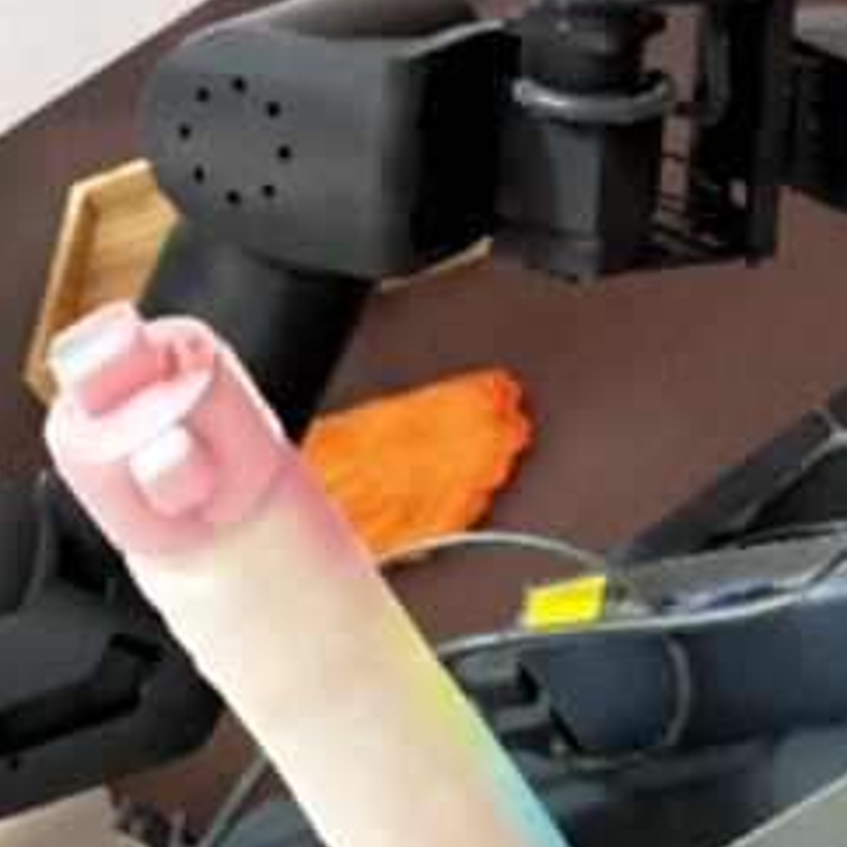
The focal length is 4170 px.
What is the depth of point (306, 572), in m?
1.276
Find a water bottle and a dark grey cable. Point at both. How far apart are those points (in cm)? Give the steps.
Water bottle: at (278, 600), depth ≈ 127.3 cm
Dark grey cable: at (771, 607), depth ≈ 134.2 cm
Gap in the image plane ≈ 15.5 cm
Depth gap = 134.2 - 127.3 = 6.9 cm
Straight-line distance = √(gap in the image plane² + depth gap²) = √(15.5² + 6.9²) = 17.0 cm
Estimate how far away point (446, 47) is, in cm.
136.5
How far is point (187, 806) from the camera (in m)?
1.792
